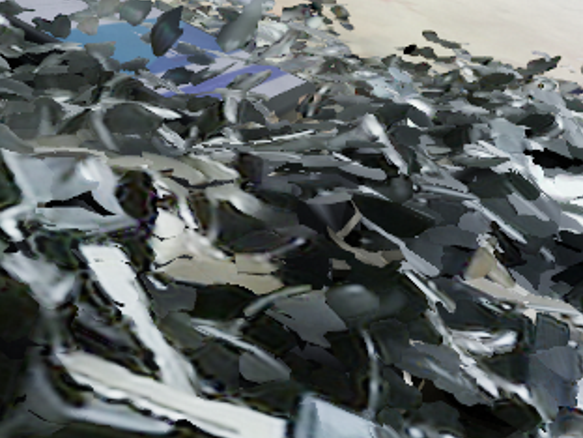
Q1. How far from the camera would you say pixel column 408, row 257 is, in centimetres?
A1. 14.6 cm

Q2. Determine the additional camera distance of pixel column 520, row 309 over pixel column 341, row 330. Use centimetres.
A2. 3.3 cm

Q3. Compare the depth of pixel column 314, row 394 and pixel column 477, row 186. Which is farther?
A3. pixel column 477, row 186

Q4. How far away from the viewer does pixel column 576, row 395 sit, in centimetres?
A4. 14.4 cm

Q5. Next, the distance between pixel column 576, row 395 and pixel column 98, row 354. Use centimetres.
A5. 8.9 cm

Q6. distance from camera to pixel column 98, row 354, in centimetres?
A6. 10.7 cm

